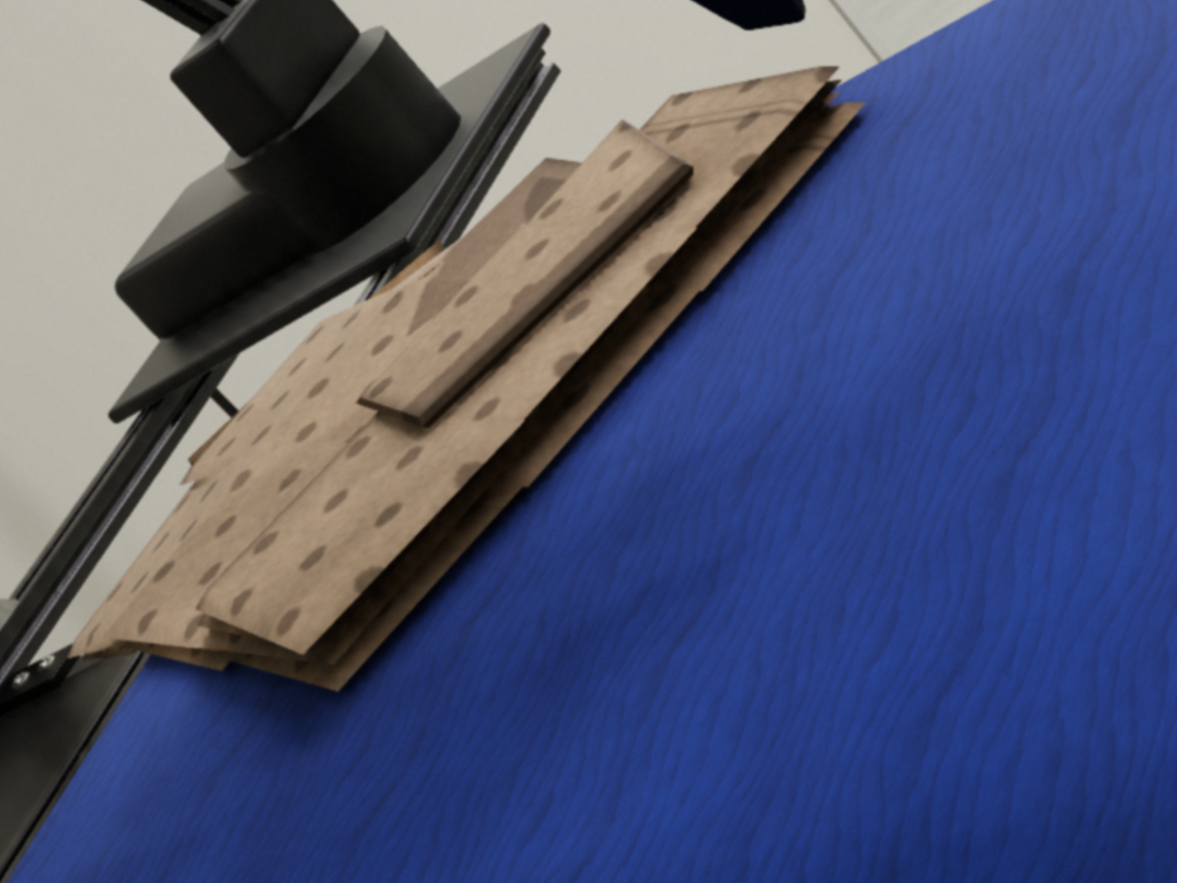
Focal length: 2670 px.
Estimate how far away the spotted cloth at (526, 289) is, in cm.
73.5
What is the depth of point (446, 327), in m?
0.728
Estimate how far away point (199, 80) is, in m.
1.252
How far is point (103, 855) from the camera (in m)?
0.661
